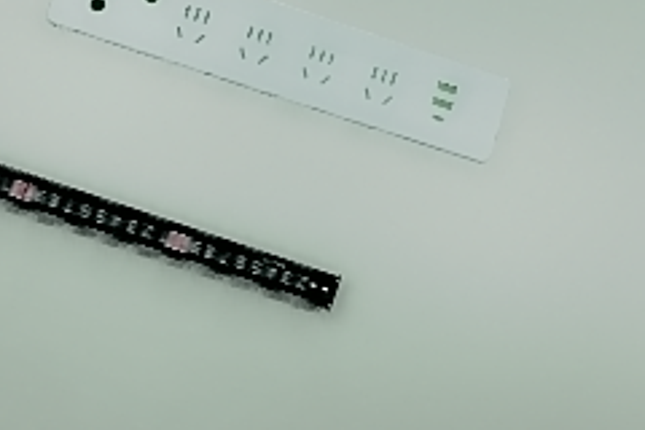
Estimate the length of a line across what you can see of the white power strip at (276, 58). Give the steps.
Real span ≈ 5.9 cm
Endpoints: (265, 93), (293, 8)
Span in pixels = √((293 − 265)² + (93 − 8)²) = 89 px
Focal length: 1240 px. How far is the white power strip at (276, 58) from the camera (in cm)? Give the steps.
Distance = focal length × real span ÷ span in pixels = 1240 × 5.9 ÷ 89 = 82.2 cm
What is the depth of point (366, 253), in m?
0.79
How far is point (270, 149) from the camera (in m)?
0.79
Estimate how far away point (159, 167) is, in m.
0.78
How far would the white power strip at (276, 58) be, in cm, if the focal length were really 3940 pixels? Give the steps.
Distance = focal length × real span ÷ span in pixels = 3940 × 5.9 ÷ 89 = 261.2 cm
